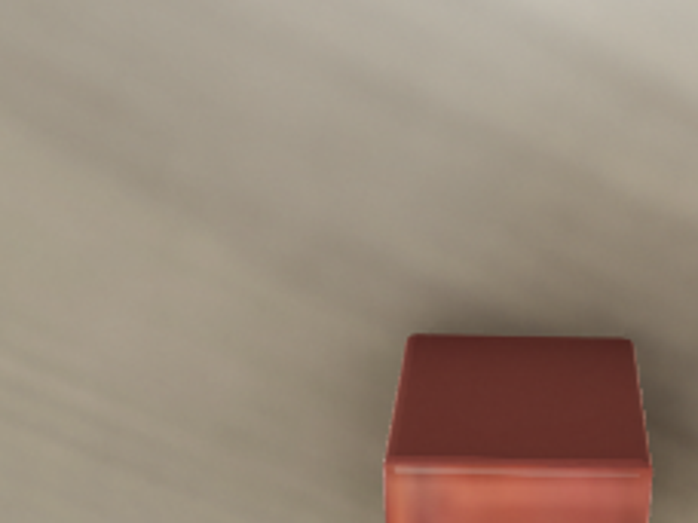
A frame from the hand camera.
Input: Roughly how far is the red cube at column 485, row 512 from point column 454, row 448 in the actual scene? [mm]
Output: 8 millimetres
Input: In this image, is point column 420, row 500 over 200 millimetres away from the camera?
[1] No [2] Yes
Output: 1
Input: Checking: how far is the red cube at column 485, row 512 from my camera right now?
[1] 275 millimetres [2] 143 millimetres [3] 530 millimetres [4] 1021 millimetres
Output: 2
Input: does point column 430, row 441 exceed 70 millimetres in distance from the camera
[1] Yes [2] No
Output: 1
